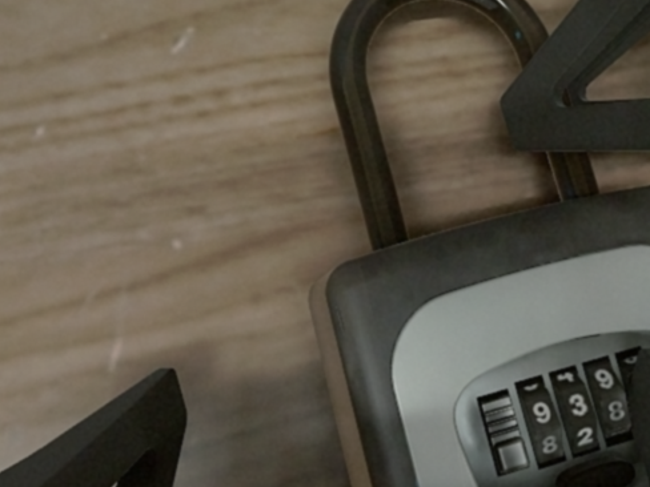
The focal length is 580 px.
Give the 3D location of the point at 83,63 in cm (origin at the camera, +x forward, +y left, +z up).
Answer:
(15.8, 6.2, 4.7)

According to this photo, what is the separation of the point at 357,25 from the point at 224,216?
0.191 ft

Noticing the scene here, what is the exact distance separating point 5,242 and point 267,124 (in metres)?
0.07

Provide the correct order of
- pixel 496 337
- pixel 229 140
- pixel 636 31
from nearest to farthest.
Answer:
pixel 496 337 < pixel 636 31 < pixel 229 140

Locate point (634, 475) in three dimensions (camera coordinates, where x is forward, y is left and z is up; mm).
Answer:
(105, -59, -44)

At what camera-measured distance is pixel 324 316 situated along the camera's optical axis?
122mm

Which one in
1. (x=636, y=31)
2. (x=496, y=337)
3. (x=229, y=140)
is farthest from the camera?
(x=229, y=140)

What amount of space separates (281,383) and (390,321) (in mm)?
49

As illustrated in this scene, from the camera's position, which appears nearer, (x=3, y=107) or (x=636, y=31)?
(x=636, y=31)

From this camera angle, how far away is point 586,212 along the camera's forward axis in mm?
113

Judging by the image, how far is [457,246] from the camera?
11.1cm

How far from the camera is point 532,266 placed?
0.11 metres

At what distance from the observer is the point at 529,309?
10.9 cm

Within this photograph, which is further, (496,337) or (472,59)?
(472,59)

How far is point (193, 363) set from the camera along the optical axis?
14.7 centimetres

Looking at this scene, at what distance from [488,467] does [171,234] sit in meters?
0.09

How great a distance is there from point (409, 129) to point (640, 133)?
0.06m

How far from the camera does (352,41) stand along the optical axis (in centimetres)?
13.5

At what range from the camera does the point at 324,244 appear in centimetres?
15.2

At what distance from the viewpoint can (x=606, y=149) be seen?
119 mm

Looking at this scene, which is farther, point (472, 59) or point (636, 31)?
point (472, 59)

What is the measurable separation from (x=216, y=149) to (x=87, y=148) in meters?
0.03

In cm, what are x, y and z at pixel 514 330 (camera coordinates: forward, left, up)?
(10.9, -3.7, -1.7)
